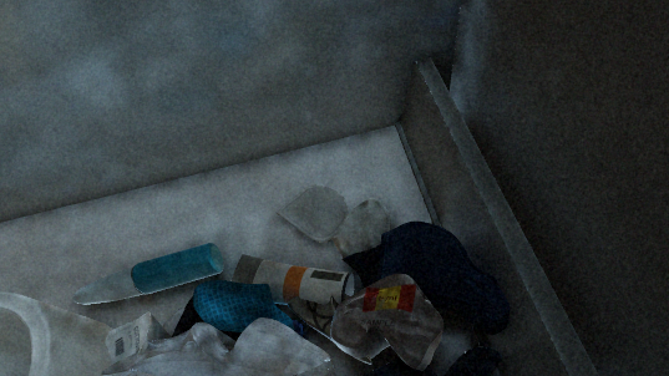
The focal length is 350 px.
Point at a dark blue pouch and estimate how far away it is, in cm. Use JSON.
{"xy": [490, 311], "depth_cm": 21.6}
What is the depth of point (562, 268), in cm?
23.2
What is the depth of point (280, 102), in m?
0.305
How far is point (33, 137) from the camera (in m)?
0.281
